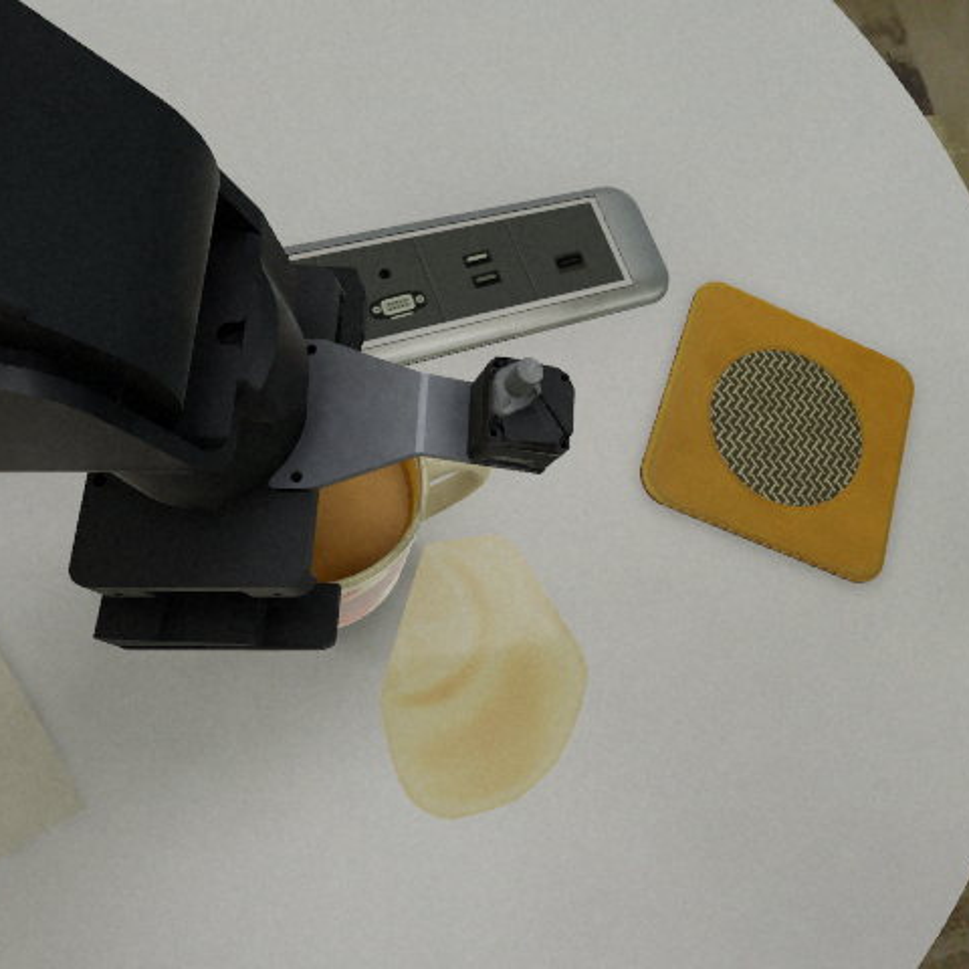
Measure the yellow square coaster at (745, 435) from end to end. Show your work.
True size ~ 15.2 cm
Edge pixels: (666, 383), (898, 477)
Size in pixels = sqrt((898 - 666)**2 + (477 - 383)**2) = 250 px
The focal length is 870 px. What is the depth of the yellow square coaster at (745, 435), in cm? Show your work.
Depth = focal length * true size / size in pixels = 870 * 15.2 / 250 = 52.9 cm
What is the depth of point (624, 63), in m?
0.568
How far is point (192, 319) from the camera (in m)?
0.182
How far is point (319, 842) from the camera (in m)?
0.380
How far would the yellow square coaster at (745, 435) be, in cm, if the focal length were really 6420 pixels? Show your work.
Depth = focal length * true size / size in pixels = 6420 * 15.2 / 250 = 390.3 cm
